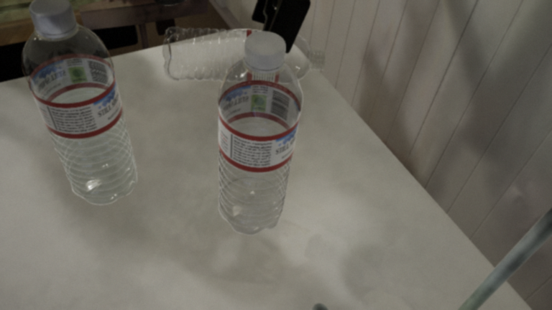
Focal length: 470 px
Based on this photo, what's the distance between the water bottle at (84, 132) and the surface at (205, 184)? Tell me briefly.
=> Roughly 0.140 meters.
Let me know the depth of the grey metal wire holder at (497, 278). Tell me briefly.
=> 0.163 meters.
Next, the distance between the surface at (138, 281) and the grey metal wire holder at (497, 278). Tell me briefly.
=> I get 0.313 meters.
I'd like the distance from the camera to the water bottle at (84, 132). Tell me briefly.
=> That's 0.367 meters.
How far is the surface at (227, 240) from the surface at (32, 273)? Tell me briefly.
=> About 0.167 meters.
